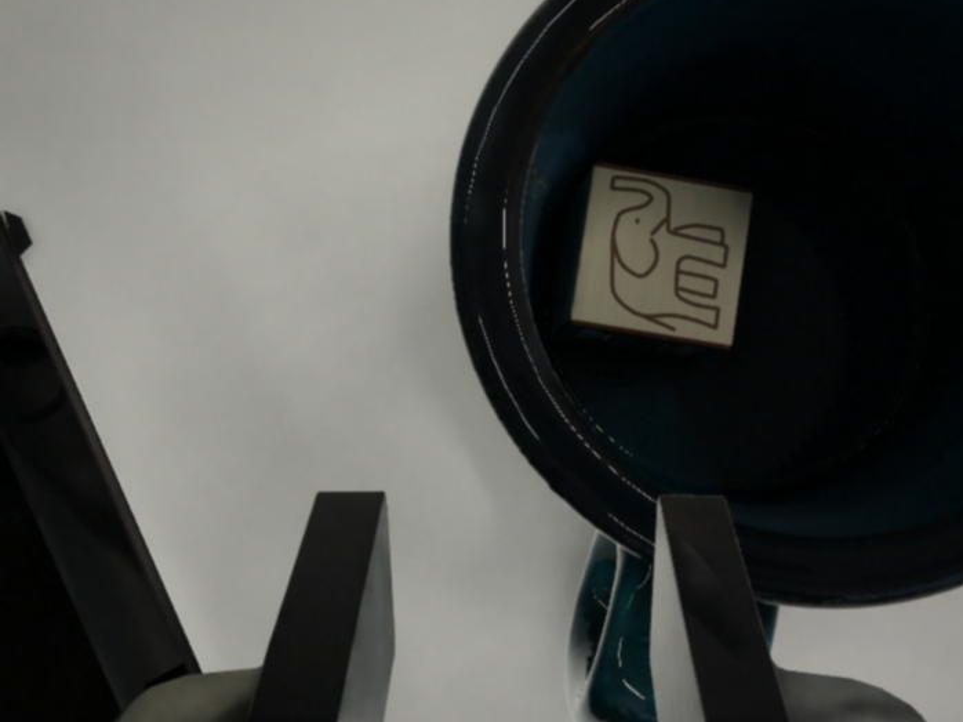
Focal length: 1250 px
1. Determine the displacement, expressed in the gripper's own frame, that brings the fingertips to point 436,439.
left by 19 millimetres, down by 50 millimetres, forward by 121 millimetres
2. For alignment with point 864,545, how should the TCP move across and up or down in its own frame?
right by 47 millimetres, down by 18 millimetres
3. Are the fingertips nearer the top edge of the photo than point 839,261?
no
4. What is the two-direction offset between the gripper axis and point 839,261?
right by 64 millimetres, down by 11 millimetres
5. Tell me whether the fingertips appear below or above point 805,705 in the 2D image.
above
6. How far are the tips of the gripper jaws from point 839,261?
about 141 millimetres
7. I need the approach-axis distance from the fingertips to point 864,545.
about 32 millimetres
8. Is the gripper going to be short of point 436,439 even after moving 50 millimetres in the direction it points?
yes
